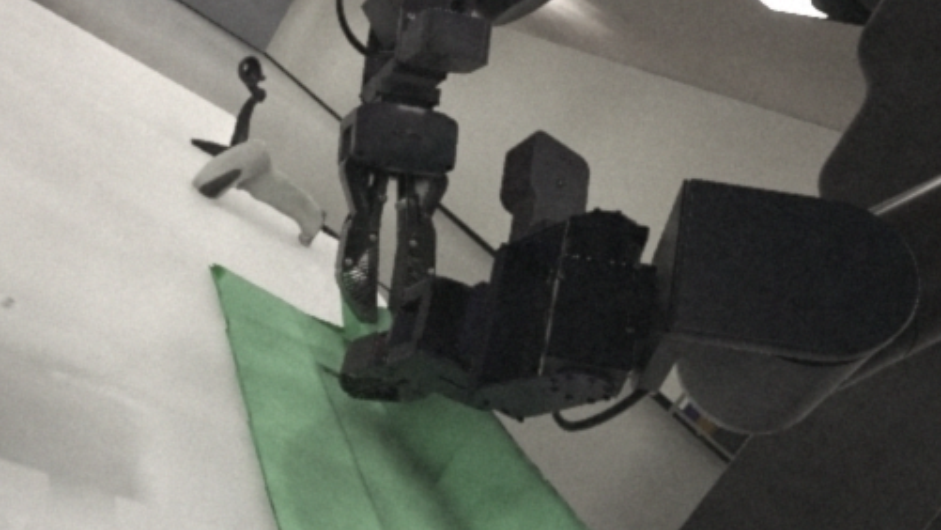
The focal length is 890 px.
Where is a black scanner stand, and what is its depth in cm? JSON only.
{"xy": [256, 74], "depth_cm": 158.8}
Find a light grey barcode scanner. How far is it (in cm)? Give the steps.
Location: (267, 188)
Endpoints: (212, 157), (326, 215)
Size in the image = √((326 − 212)² + (215 − 157)²) = 128 px
Physical size ≈ 15.6 cm
Distance = focal length × physical size / size in the image = 890 × 15.6 / 128 = 108.5 cm
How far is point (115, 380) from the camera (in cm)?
51.6
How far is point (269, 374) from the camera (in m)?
0.639
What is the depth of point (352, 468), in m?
0.574
